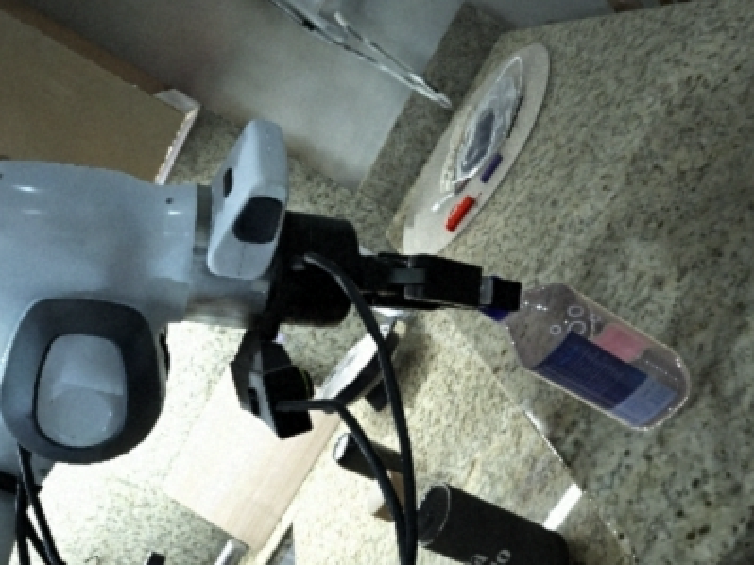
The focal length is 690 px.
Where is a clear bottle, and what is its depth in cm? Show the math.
Pixel: (594, 346)
Edge pixels: (569, 394), (617, 317)
Size in the image = √((617 − 569)² + (394 − 317)²) = 91 px
Real size ≈ 6.8 cm
Distance = focal length × real size ÷ size in the image = 690 × 6.8 ÷ 91 = 51.6 cm
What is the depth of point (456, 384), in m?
1.185
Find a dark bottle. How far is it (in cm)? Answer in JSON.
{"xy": [473, 520], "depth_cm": 70.9}
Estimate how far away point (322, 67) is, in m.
1.453
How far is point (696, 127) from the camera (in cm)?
69.8
